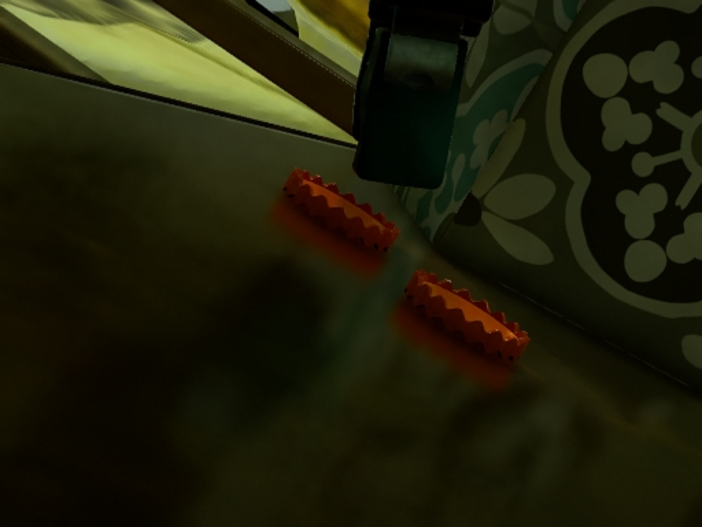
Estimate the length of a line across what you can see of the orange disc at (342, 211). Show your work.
Actual span ≈ 3.2 cm
Edge pixels: (287, 179), (394, 241)
Span in pixels = √((394 - 287)² + (241 - 179)²) = 124 px
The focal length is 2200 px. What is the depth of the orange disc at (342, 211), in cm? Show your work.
Distance = focal length × actual span / span in pixels = 2200 × 3.2 / 124 = 56.8 cm
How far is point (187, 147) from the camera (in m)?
0.551
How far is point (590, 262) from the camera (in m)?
0.627
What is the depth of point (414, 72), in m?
0.525
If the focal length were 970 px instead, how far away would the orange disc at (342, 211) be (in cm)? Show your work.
Distance = focal length × actual span / span in pixels = 970 × 3.2 / 124 = 25.0 cm
